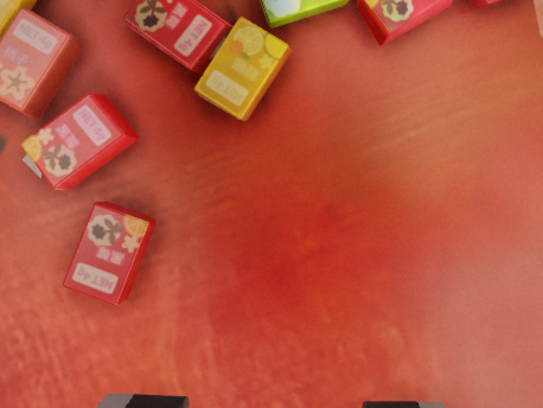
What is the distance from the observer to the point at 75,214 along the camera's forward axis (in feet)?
0.398

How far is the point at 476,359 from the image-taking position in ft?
0.392

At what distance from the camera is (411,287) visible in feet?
0.391

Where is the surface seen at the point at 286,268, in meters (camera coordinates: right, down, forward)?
(0.005, 0.019, 0.120)

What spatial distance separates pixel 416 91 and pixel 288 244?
0.059 m

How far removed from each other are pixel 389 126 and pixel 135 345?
98 mm

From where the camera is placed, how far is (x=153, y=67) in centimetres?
11.9

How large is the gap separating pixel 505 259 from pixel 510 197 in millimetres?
18

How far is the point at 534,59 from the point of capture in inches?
4.55

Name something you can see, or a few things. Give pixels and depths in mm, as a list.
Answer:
- pink packet (32, 56): 113 mm
- red packet (106, 129): 113 mm

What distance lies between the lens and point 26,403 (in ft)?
0.406

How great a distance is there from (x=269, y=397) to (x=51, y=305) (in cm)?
6.9

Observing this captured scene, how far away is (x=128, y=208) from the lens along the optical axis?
0.121 meters

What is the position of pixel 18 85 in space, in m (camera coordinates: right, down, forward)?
(-0.070, -0.033, 0.113)

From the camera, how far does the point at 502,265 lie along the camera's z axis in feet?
0.388
